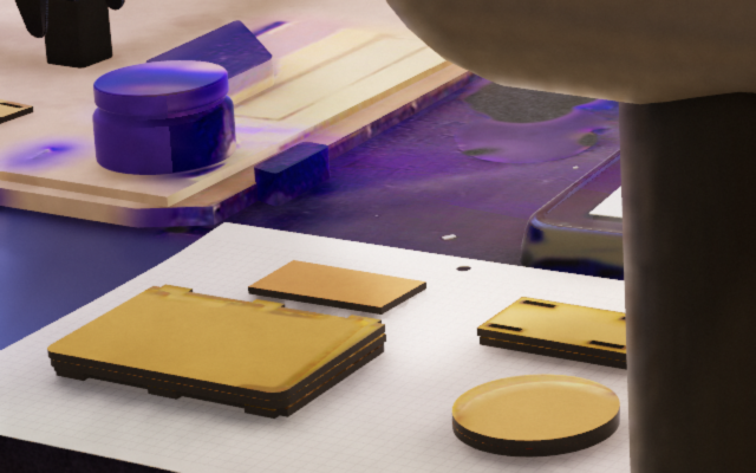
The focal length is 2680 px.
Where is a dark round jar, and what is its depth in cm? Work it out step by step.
Position in the image: (142, 105)
Edges: (93, 124), (233, 111)
Size in pixels = √((233 − 93)² + (124 − 111)²) = 141 px
Actual size ≈ 6.1 cm
Depth = focal length × actual size ÷ size in pixels = 2680 × 6.1 ÷ 141 = 115.9 cm
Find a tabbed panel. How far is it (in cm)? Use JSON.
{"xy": [256, 351], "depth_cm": 95.3}
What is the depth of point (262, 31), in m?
1.38
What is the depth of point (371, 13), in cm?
140.5
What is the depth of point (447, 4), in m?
0.50
